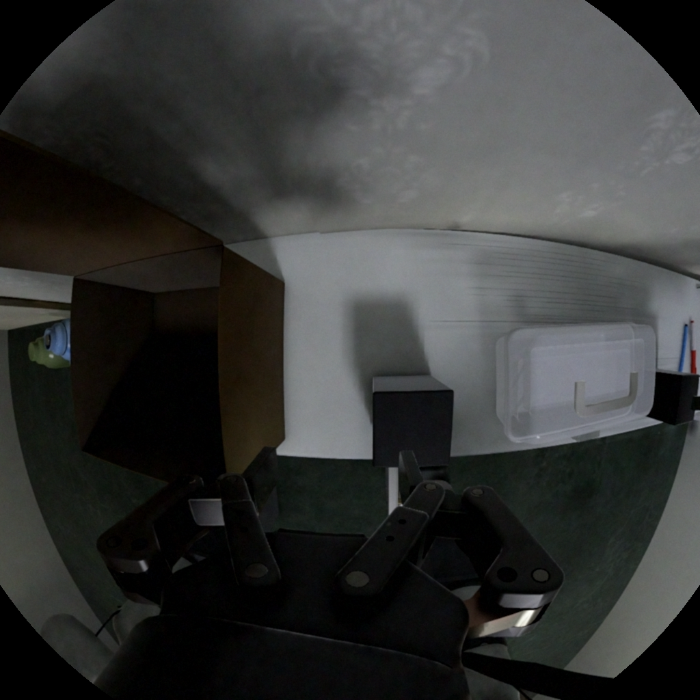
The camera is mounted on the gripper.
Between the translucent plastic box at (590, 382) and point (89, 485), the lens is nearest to the translucent plastic box at (590, 382).
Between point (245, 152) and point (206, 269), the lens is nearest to point (245, 152).
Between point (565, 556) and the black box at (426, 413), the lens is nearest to the black box at (426, 413).
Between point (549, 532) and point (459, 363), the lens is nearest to point (459, 363).
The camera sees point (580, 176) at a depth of 20 cm.
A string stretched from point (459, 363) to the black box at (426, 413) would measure 15 cm.
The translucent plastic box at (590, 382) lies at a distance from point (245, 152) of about 44 cm.
